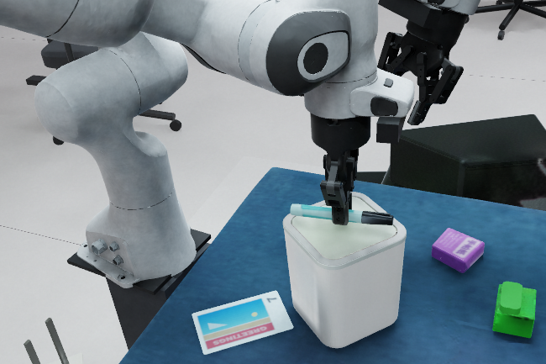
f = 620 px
<question>How wide should I open the fingers to get around the purple box at x=458, y=256? I need it in cm.</question>
<answer>around 7.0cm</answer>
<question>So how long's the postcard? I need it in cm.</question>
<answer>around 14.1cm</answer>
<question>How long is the green block from one end to the other? I need it in cm.</question>
<answer>around 7.4cm</answer>
<question>Work out how far the purple box at x=458, y=256 is from the camera's viewpoint. I need it in cm.</question>
<answer>around 100.2cm</answer>
